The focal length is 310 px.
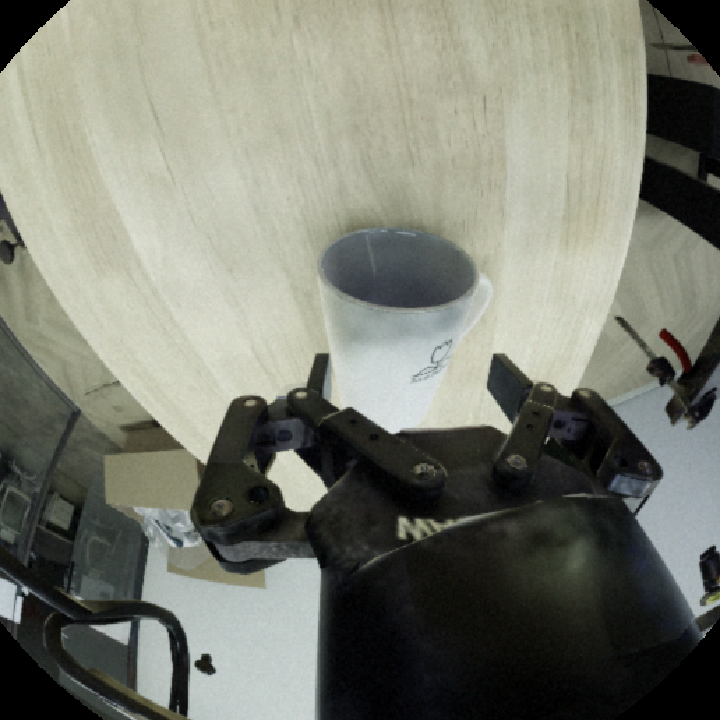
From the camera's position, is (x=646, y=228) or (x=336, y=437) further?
(x=646, y=228)

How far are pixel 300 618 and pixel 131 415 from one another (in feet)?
4.803

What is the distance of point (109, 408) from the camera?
1364mm

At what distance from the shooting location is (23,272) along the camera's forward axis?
73.3 cm

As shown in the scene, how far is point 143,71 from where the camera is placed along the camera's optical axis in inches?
3.48

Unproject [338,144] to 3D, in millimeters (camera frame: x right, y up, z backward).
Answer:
(-12, 118, -142)

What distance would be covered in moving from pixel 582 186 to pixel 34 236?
42.8 cm

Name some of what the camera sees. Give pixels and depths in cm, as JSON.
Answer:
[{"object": "white mug", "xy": [405, 355], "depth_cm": 14.6}]

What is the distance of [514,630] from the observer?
0.077ft

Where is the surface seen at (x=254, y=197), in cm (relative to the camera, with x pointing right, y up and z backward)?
(-6.3, 9.6, -15.9)

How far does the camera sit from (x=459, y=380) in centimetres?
29.1

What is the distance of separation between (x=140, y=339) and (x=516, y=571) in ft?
0.960

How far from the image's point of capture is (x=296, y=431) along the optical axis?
0.111 metres

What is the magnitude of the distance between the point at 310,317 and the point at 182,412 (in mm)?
197

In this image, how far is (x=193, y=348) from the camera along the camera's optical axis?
238mm

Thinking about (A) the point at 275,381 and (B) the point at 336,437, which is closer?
(B) the point at 336,437

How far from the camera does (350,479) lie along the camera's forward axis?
78 millimetres

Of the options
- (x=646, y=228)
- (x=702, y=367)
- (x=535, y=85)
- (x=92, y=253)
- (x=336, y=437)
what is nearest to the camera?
(x=336, y=437)
